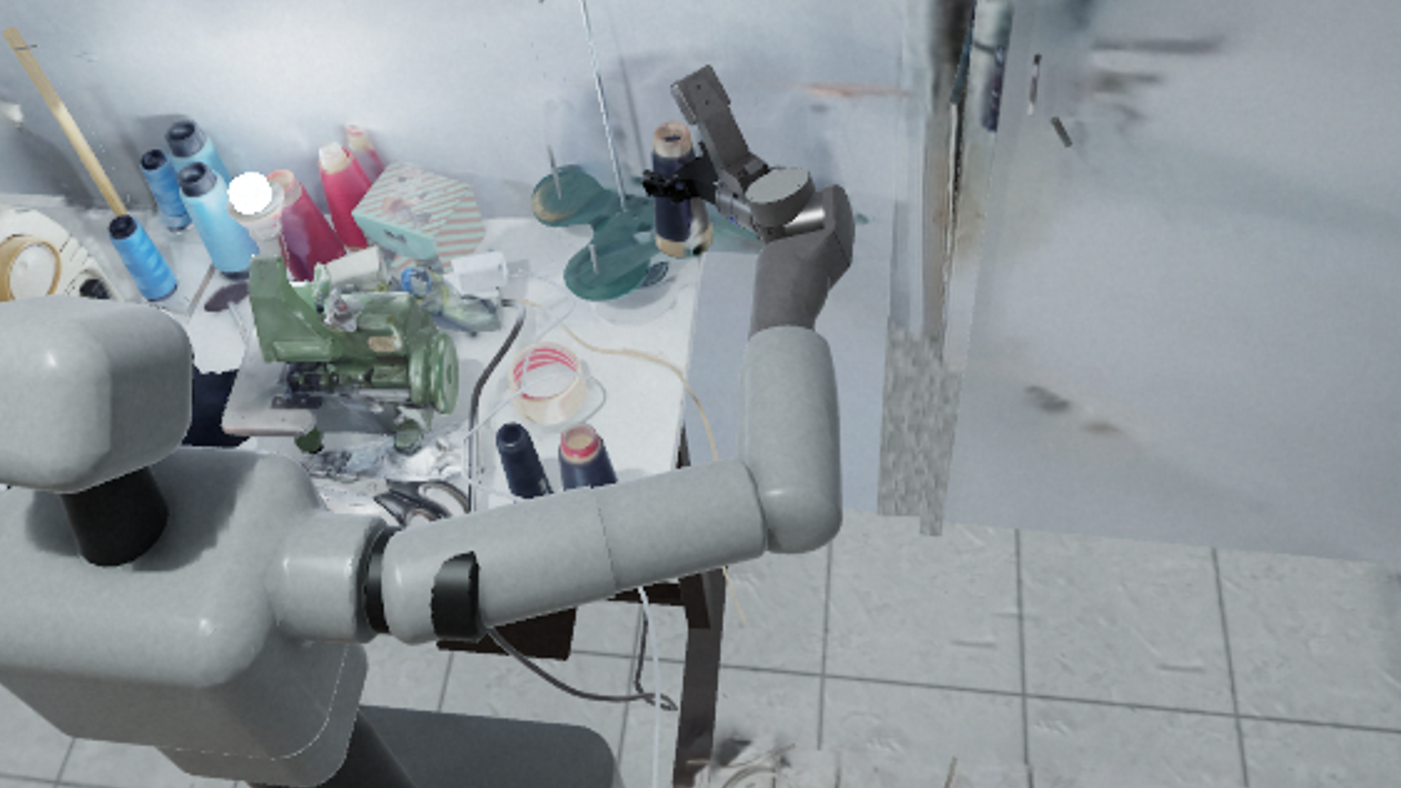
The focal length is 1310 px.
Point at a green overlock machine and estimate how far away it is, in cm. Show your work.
Location: (407, 377)
Endpoints: (246, 346), (458, 383)
Span in pixels = √((458 − 246)² + (383 − 346)²) = 215 px
True span ≈ 26.5 cm
Distance = focal length × true span / span in pixels = 1310 × 26.5 / 215 = 161.5 cm
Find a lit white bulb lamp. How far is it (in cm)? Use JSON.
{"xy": [258, 195], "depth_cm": 157.7}
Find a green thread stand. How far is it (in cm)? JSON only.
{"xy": [569, 195], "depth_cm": 169.3}
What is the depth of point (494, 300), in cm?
168.1
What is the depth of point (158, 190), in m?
1.848
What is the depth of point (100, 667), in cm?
97.1
